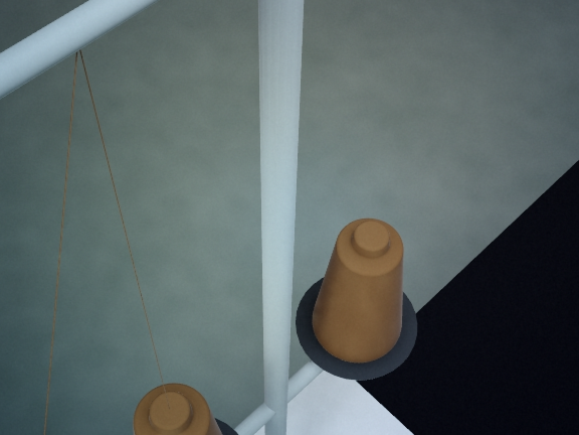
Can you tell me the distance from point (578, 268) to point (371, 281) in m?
1.34

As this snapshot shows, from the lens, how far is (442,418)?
5.304ft

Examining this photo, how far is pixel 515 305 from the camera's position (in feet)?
5.72

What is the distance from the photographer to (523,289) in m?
1.76

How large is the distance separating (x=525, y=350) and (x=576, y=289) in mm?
178

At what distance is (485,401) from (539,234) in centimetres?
39.0

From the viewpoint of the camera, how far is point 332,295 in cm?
58.8

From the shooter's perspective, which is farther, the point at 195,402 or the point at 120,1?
the point at 195,402

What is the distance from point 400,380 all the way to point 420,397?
48 mm

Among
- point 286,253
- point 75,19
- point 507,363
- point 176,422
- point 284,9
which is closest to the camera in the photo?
point 75,19

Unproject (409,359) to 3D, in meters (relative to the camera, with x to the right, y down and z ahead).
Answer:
(0.223, 0.264, 1.678)

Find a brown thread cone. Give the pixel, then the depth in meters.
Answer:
[356,272], 0.552 meters

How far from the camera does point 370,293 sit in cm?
56.5

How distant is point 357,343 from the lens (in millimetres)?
611

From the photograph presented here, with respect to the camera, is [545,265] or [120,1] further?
[545,265]

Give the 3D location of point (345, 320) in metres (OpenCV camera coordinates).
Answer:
(0.037, 0.068, 0.594)

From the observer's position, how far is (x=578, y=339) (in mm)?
1706

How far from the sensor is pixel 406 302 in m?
0.66
